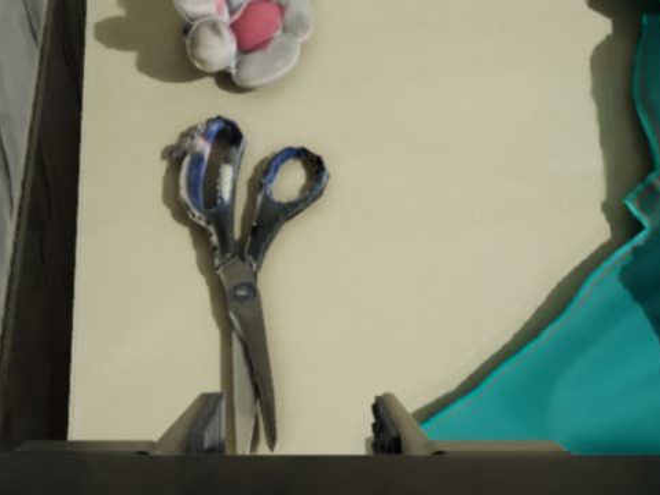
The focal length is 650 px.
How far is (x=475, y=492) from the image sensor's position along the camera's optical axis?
89 millimetres

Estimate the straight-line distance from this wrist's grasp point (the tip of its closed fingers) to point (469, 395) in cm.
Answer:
14.5

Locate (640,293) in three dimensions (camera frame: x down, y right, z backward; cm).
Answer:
(2.3, 15.4, -32.7)

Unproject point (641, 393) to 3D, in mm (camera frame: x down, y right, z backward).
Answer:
(68, 145, -307)

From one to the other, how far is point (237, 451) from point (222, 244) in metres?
0.104

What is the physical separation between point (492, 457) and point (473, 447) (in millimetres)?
13

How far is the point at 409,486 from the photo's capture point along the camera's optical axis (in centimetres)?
9.1

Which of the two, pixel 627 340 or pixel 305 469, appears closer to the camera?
pixel 305 469

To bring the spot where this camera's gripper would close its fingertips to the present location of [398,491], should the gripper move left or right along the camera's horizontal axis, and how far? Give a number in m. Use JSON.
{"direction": "right", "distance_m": 0.019}

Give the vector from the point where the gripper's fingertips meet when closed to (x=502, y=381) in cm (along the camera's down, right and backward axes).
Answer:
(1.1, 9.2, -12.7)

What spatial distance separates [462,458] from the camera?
0.103 meters

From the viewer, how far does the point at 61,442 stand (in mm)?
117

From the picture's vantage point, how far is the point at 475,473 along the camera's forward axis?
0.096m

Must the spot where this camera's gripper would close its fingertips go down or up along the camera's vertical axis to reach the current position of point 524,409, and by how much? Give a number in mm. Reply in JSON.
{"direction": "down", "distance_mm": 22}

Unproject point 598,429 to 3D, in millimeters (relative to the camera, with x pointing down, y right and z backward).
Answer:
(83, 123, -300)

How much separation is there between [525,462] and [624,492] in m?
0.015

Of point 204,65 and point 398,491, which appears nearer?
point 398,491

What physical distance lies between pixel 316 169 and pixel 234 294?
0.289 feet

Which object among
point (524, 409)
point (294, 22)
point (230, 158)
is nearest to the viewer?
point (524, 409)

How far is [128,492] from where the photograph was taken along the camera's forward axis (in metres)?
0.087

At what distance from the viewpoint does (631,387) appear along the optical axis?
309 mm

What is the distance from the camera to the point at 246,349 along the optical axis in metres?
0.313

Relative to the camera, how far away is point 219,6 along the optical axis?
14.55 inches

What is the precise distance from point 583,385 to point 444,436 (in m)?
0.072

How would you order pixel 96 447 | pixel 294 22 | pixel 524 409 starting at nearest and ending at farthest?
pixel 96 447 → pixel 524 409 → pixel 294 22

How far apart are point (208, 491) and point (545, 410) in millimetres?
249

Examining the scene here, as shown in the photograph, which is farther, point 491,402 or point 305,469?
point 491,402
